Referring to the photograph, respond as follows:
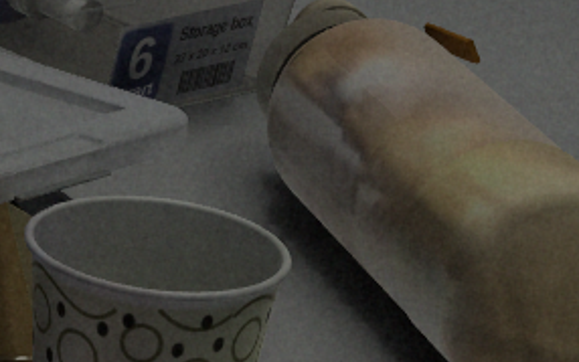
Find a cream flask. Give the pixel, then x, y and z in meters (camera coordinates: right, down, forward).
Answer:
(454, 243), at (0.062, 0.024, 1.279)

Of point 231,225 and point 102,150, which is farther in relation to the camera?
point 102,150

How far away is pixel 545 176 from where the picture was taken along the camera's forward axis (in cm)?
128.6

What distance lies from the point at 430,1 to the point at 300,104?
0.395 meters

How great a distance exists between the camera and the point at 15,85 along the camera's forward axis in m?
1.399

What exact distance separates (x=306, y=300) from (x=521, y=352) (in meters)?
0.118

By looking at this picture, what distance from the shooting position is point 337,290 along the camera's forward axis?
1396mm

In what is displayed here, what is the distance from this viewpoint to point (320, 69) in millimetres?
1424

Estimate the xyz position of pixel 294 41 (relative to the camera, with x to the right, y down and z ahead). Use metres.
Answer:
(0.002, -0.061, 1.478)

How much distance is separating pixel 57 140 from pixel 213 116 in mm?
273

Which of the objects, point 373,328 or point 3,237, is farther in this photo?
point 373,328

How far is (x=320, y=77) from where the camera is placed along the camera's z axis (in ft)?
4.659

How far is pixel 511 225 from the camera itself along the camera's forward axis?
127.5 centimetres

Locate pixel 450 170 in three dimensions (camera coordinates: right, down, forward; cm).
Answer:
(6.2, -0.4, 131.0)

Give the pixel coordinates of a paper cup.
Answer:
[132, 272]

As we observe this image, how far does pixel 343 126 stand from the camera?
4.546ft

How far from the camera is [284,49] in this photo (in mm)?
1480

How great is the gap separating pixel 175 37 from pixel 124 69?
3.1 centimetres
